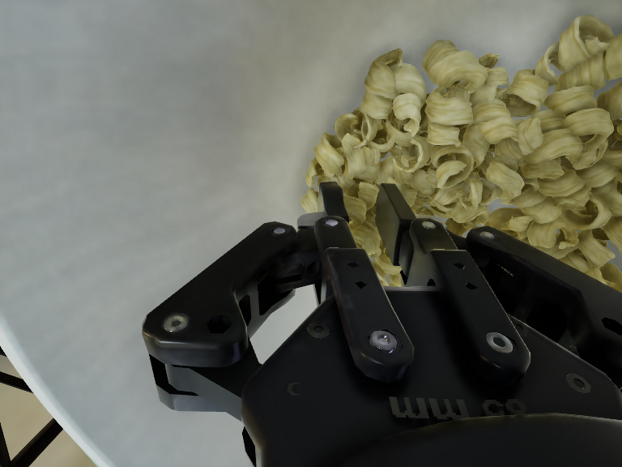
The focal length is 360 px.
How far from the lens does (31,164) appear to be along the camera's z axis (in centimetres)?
7.9

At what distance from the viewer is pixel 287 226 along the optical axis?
0.121 meters

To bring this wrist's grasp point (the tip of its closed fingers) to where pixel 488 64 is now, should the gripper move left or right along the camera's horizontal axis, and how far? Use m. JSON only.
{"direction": "right", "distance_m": 0.062}

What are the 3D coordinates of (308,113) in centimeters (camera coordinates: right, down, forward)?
(-0.1, -5.5, 16.4)

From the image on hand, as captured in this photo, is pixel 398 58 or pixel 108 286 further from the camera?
pixel 398 58

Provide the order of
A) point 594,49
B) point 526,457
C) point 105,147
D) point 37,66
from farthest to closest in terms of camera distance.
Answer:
point 594,49 → point 105,147 → point 37,66 → point 526,457

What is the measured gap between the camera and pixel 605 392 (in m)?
0.075

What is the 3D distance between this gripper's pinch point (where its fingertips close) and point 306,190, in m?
0.032

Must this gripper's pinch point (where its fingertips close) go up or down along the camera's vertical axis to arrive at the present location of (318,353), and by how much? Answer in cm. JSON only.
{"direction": "down", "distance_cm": 4.3}

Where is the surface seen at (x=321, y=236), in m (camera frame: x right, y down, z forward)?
(0.004, 0.001, 0.116)

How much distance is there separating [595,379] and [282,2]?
0.126 m

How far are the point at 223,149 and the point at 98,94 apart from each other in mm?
53

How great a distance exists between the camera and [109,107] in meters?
0.087

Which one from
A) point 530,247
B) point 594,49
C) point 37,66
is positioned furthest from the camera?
point 594,49

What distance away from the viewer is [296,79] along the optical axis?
0.465 ft

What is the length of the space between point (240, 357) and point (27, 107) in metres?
0.069

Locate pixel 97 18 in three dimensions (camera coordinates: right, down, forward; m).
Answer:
(-0.043, -0.043, 0.072)

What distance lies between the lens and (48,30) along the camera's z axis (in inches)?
2.60

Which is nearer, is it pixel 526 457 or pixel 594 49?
pixel 526 457

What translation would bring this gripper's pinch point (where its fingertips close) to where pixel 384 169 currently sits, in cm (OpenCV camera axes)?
(1.8, -1.9, 2.1)

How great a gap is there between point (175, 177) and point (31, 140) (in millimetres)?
46

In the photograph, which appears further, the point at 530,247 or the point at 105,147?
the point at 530,247

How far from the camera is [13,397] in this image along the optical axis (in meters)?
1.022

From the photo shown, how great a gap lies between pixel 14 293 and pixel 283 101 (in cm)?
10.9

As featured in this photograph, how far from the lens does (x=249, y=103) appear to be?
0.131 meters

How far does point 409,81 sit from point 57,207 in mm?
142

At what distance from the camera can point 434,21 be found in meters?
0.157
